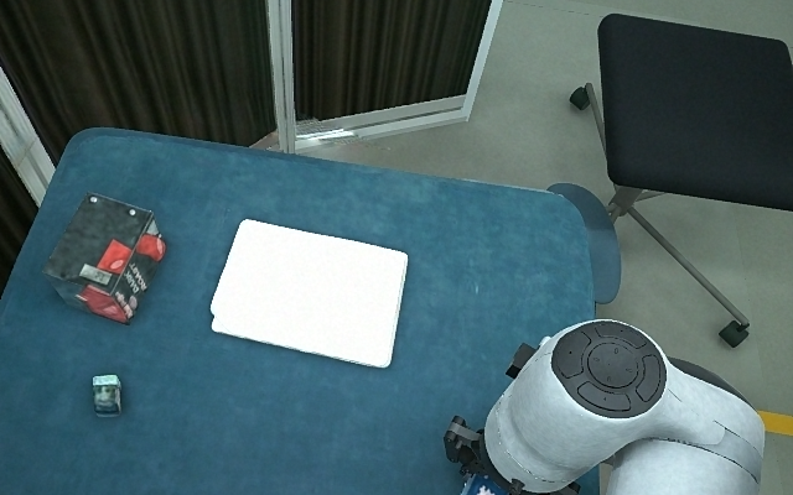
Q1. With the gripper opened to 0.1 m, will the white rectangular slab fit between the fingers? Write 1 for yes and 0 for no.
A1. 0

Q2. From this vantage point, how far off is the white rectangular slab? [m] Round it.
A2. 0.87 m.

